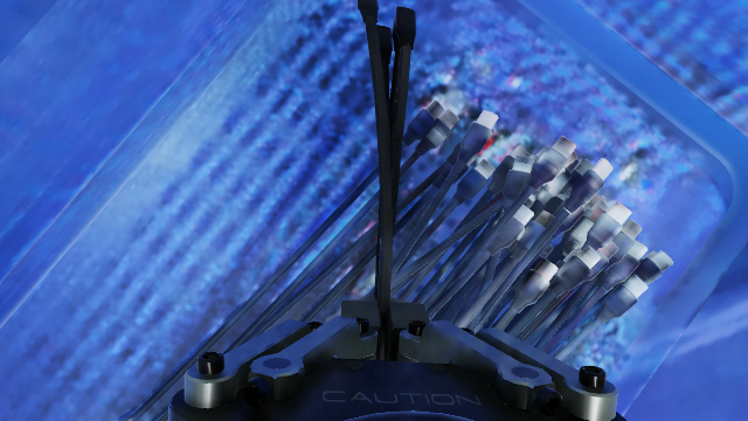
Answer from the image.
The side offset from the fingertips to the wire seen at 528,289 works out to 7 cm to the right.
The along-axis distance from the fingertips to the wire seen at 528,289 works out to 2 cm.
